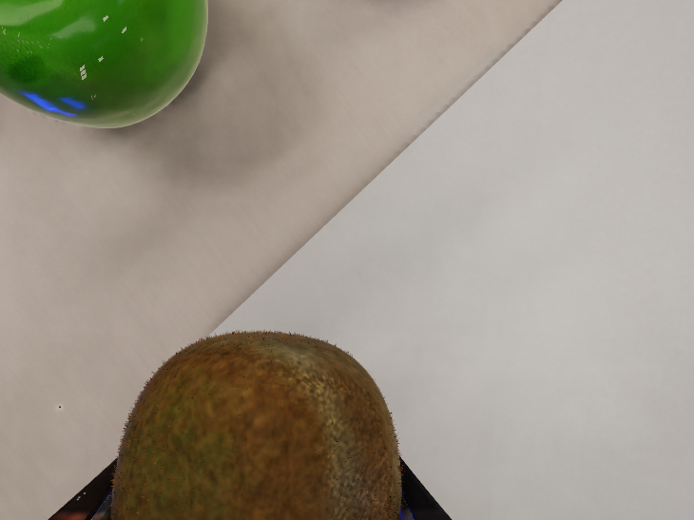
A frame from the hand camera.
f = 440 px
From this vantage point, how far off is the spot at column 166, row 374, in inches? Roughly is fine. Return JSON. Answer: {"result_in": 3}
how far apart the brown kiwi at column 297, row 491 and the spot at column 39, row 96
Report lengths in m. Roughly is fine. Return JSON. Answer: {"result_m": 0.13}
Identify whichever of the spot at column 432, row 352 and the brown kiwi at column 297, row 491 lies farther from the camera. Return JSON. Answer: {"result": "spot at column 432, row 352"}
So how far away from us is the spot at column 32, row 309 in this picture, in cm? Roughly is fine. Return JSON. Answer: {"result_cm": 17}
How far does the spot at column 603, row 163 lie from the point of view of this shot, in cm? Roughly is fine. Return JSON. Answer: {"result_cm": 18}
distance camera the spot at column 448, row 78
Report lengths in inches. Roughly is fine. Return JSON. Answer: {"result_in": 7}
